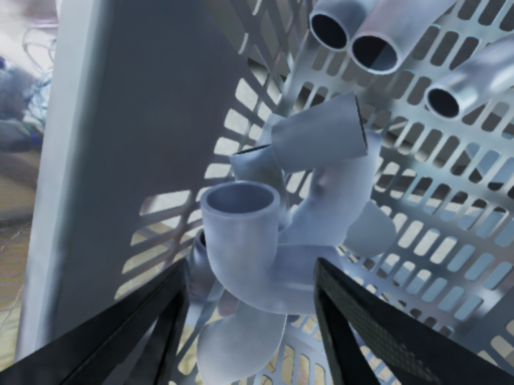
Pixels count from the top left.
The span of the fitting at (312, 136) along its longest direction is 67mm.
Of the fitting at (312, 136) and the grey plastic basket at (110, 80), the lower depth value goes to the grey plastic basket.
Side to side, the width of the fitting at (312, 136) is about 38mm.
